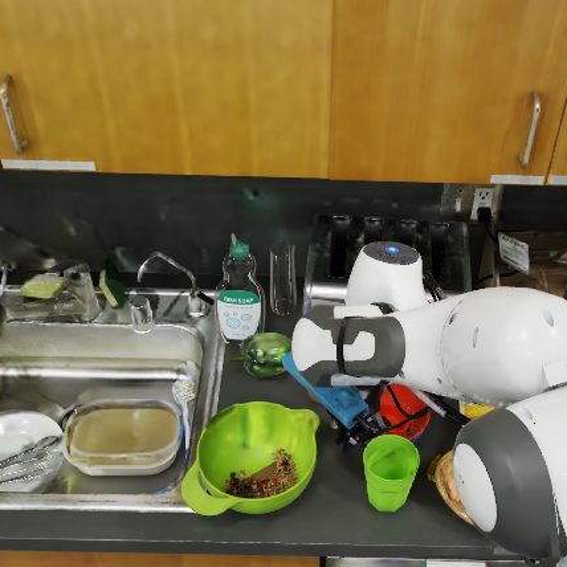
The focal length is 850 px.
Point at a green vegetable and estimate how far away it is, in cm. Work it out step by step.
Location: (257, 347)
Opposite edges: (258, 333), (258, 375)
Size in pixels = 375 − 333 = 42 px
Real size ≈ 7.5 cm
Depth = focal length × real size ÷ size in pixels = 850 × 7.5 ÷ 42 = 151.8 cm
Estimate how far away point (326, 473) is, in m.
1.412
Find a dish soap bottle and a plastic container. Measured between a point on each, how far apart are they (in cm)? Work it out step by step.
Dish soap bottle: at (229, 313), depth ≈ 153.1 cm
Plastic container: at (94, 427), depth ≈ 158.7 cm
Difference across the image ≈ 33.3 cm
Depth difference = 158.7 − 153.1 = 5.6 cm
Straight-line distance = √(difference across the image² + depth difference²) = √(33.3² + 5.6²) = 33.8 cm
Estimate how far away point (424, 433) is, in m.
1.474
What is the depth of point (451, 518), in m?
1.359
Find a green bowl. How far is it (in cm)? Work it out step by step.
Location: (286, 435)
Opposite edges: (196, 458), (316, 458)
Size in pixels = 316 − 196 = 120 px
Real size ≈ 18.7 cm
Depth = focal length × real size ÷ size in pixels = 850 × 18.7 ÷ 120 = 132.5 cm
